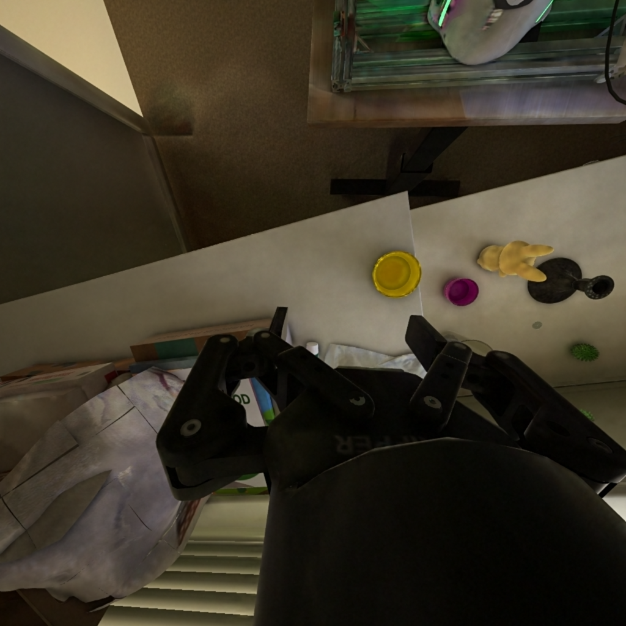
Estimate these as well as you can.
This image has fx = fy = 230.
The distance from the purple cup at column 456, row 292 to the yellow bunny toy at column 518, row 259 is 12.9 centimeters.
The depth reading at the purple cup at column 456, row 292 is 51.1 centimeters.
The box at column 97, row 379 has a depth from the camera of 34.8 centimeters.
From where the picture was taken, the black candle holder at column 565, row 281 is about 44.4 centimeters away.
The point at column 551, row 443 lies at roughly 7.3 centimeters from the camera.
